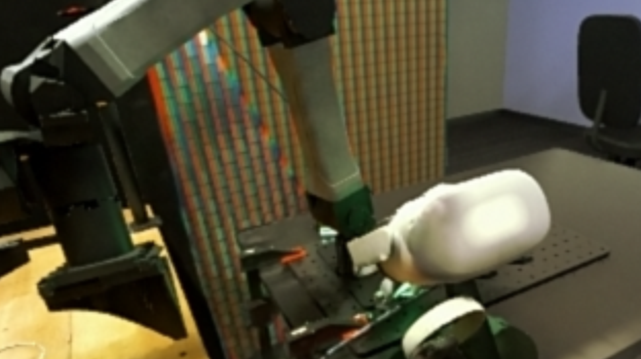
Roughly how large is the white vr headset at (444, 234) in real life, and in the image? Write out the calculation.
Actual size ≈ 20.9 cm
Opposite edges: (353, 263), (546, 203)
Apparent size = √((546 - 353)² + (263 - 203)²) = 202 px
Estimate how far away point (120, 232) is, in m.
0.436
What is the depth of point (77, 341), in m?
0.599
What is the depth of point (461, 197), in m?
0.427
